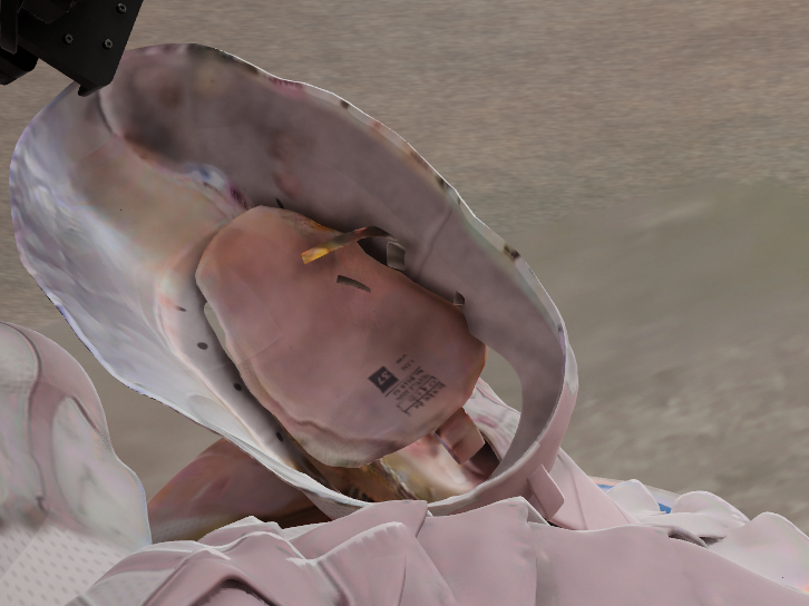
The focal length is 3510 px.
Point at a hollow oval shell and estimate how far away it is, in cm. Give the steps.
Position in the image: (175, 212)
Edges: (217, 434), (406, 142)
Size in pixels = √((406 - 217)² + (434 - 142)²) = 348 px
Physical size ≈ 13.3 cm
Depth = focal length · physical size / size in pixels = 3510 · 13.3 / 348 = 134.1 cm
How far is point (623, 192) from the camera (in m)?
3.101
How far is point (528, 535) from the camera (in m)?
1.027
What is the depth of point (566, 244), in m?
2.956
